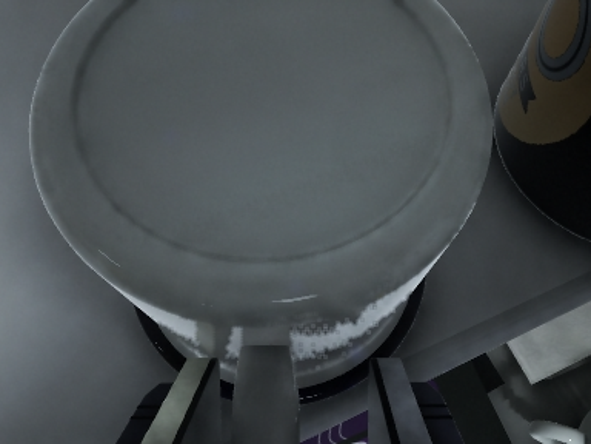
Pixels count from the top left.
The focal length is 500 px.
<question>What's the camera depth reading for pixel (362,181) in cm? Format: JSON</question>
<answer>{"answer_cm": 7.8}</answer>
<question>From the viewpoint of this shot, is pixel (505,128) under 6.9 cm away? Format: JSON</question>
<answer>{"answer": false}</answer>
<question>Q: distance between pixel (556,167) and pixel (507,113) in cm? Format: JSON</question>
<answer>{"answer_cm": 2.8}</answer>
